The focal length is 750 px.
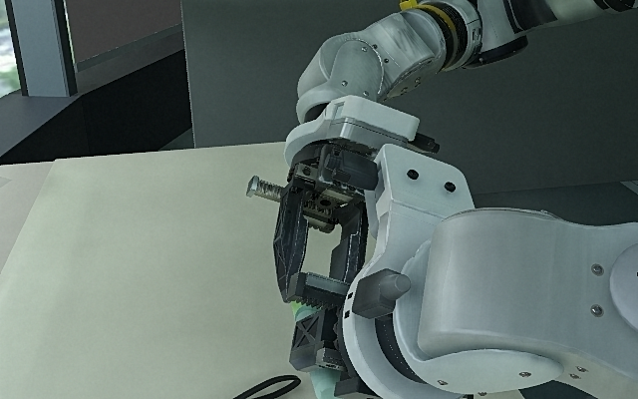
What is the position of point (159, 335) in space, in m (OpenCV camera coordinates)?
(-0.125, 0.107, 0.592)

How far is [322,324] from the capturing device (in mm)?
346

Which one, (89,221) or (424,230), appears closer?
(424,230)

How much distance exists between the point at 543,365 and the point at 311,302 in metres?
0.13

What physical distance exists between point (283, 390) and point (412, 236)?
23.4cm

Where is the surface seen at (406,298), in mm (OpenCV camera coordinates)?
(32, 37, 279)

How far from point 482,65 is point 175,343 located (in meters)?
0.35

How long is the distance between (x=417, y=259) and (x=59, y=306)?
0.44 m

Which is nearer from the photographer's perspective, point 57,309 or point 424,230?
point 424,230

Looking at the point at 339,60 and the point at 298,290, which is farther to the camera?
the point at 339,60

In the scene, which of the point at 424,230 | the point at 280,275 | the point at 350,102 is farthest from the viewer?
the point at 280,275

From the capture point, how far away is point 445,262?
25.5cm

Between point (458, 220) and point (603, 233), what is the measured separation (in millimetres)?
47

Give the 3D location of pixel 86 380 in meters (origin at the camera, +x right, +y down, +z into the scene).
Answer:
(-0.167, 0.130, 0.540)

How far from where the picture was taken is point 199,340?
1.915 ft

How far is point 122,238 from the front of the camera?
0.76m

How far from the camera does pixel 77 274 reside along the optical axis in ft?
2.26

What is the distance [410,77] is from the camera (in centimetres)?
56.3

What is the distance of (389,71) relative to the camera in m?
0.55

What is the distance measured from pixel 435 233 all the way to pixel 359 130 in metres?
0.18

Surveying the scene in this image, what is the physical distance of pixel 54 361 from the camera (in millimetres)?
563

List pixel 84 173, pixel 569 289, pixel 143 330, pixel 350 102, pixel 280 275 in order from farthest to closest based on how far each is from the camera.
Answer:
pixel 84 173 > pixel 143 330 > pixel 280 275 > pixel 350 102 > pixel 569 289

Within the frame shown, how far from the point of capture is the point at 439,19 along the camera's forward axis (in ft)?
1.96
